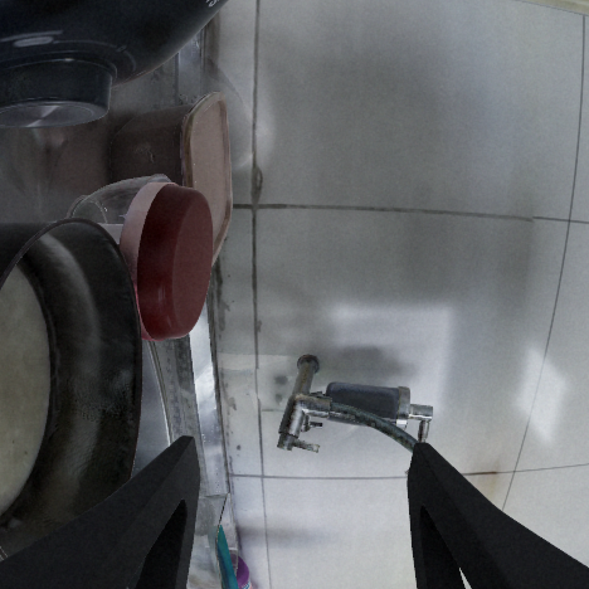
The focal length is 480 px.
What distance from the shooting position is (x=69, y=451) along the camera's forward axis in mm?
301

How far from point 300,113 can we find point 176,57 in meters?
0.175

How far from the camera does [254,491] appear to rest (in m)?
0.796

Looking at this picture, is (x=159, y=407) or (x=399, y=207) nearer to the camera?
(x=159, y=407)

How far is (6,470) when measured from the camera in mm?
252

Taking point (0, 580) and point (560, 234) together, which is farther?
point (560, 234)

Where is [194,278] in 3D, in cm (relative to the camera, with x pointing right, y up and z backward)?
(-7.6, 1.2, -35.9)

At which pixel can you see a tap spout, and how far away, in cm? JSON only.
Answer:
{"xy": [350, 413], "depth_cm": 59.3}

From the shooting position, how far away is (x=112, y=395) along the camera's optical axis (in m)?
0.318

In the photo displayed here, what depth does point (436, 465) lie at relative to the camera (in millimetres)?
89

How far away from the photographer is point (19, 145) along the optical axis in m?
0.269

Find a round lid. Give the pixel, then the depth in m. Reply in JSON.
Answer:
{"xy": [179, 225], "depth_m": 0.311}

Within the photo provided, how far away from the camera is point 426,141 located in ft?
1.956

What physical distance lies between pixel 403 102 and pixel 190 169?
0.331 meters

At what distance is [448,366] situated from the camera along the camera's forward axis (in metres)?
0.701

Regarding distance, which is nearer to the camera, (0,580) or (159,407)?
(0,580)

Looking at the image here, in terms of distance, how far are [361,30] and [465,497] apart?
61.1 centimetres

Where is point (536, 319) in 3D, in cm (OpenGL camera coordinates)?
(37.0, -3.7, -66.8)

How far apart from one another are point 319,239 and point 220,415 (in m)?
0.318
